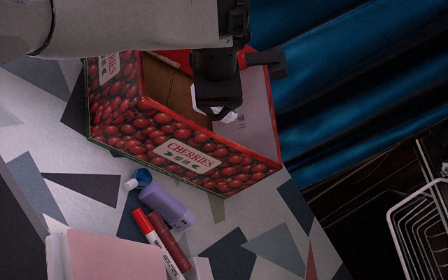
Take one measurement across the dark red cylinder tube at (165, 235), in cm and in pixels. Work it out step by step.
Real size ≈ 9.7 cm
Opposite edges: (151, 212), (187, 270)
Size in the image = sqrt((187 - 151)^2 + (270 - 212)^2) = 68 px
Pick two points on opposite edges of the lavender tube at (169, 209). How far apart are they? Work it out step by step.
Real size ≈ 8.7 cm
Opposite edges: (144, 188), (189, 226)
Size in the image = sqrt((189 - 144)^2 + (226 - 188)^2) = 59 px
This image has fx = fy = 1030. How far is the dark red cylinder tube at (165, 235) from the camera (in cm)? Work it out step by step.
Depth = focal length * real size / size in the image = 1030 * 9.7 / 68 = 146.9 cm
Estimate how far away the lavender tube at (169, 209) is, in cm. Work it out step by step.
Depth = focal length * real size / size in the image = 1030 * 8.7 / 59 = 151.9 cm
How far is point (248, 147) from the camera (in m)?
1.615
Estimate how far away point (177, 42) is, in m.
1.260
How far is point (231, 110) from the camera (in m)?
1.513
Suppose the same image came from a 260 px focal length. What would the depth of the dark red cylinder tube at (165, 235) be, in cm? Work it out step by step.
Depth = focal length * real size / size in the image = 260 * 9.7 / 68 = 37.1 cm
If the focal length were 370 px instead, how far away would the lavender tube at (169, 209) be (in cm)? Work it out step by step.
Depth = focal length * real size / size in the image = 370 * 8.7 / 59 = 54.6 cm
